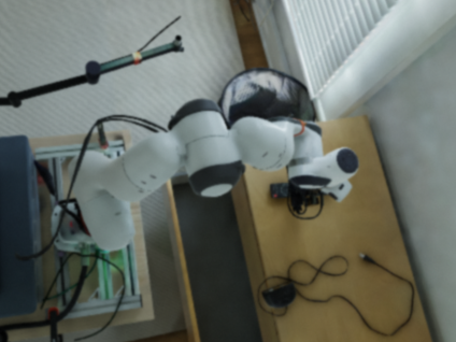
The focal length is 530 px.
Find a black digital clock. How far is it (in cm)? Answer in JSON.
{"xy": [273, 298], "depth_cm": 158.5}
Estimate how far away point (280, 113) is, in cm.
217.9
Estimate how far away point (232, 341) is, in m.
2.011
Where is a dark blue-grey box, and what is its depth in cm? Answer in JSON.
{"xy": [25, 218], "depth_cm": 146.0}
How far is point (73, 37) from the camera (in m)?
2.596
